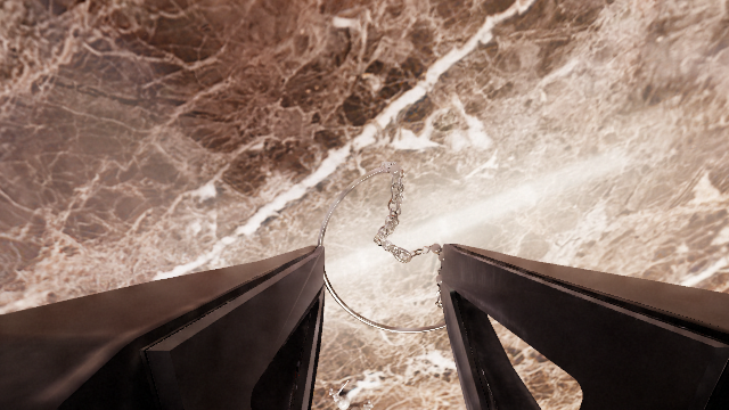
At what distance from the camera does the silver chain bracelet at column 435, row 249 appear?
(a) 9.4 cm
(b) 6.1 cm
a
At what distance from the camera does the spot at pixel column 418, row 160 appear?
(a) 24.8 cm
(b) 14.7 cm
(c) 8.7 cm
b
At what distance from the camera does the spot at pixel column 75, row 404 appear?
2.0 cm
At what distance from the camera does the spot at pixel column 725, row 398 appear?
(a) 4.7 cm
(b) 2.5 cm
b
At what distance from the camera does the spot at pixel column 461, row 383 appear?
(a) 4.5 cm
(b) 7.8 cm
b
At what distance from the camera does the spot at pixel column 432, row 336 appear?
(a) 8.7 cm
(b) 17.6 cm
b
